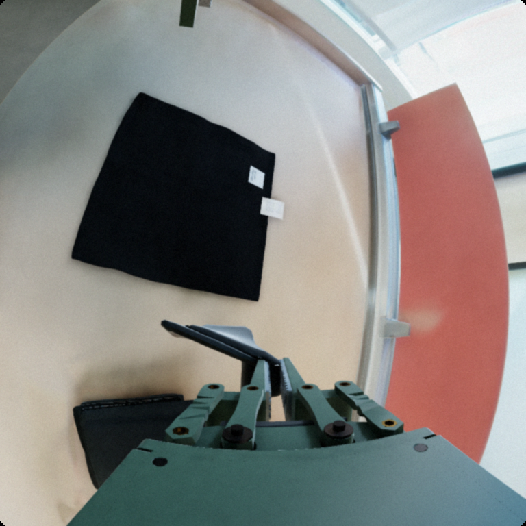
- Relative to the gripper, how far over to the left or right is the black towel at (190, 211)? Tell me briefly.
- For the black towel at (190, 211): 0.127m left.
- Find the depth of the black towel at (190, 211). Answer in a sentence.
- That's 0.395m.
- For the gripper to line up with the black towel at (190, 211), what vertical move in the end effector's frame is needed? Tell me briefly.
- About 0.190m up.
